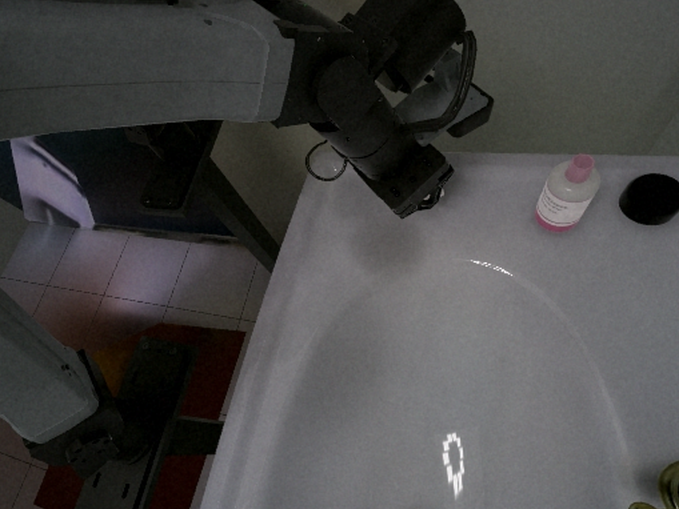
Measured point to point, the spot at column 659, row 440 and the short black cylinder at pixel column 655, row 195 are 24.3 cm apart.
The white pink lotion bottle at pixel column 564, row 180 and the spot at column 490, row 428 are 29.5 cm apart.
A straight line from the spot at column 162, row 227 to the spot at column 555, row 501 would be 148.0 cm long.
